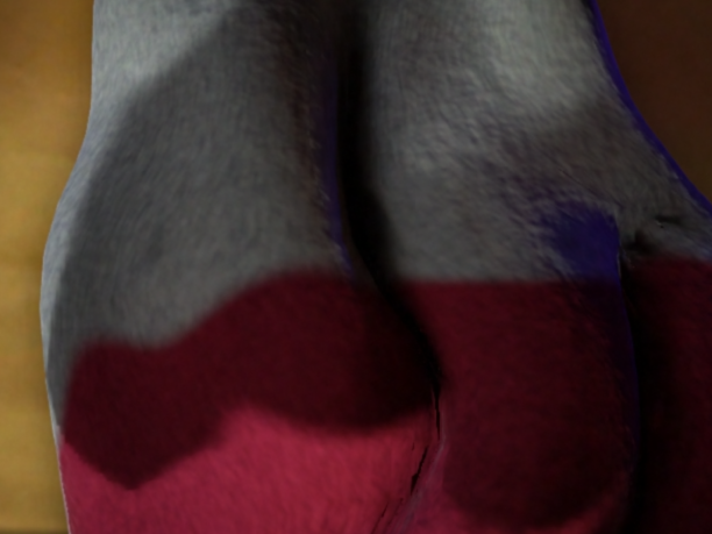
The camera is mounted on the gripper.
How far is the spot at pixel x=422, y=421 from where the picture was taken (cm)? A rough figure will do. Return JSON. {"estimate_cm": 11}
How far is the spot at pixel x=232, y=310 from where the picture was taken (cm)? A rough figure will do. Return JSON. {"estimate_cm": 11}
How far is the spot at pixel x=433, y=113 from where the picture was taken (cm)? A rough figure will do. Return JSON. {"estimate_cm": 12}
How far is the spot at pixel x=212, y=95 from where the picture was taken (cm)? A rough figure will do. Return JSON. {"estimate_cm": 12}
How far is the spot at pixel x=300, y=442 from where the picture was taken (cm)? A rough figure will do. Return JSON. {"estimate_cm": 11}
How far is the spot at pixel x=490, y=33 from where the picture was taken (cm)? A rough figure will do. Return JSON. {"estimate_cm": 12}
